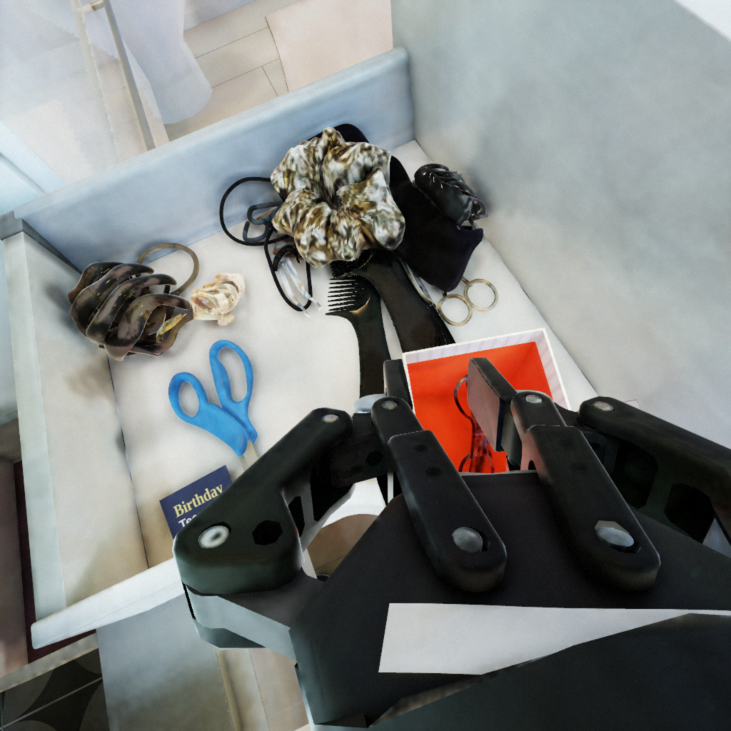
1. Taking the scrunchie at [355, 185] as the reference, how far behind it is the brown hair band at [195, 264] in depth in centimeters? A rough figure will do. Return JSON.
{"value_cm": 6}
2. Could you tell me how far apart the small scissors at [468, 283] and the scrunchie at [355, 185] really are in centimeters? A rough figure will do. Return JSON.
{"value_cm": 11}
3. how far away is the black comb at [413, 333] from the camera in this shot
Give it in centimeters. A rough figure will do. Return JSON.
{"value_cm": 30}
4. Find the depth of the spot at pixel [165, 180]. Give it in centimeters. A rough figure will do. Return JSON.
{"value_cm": 32}
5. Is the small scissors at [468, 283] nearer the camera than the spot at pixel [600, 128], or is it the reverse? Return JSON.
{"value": "spot at pixel [600, 128]"}
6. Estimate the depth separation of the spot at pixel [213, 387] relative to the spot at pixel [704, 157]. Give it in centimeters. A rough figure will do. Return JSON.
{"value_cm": 17}
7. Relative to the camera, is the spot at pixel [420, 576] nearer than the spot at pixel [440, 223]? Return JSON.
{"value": true}
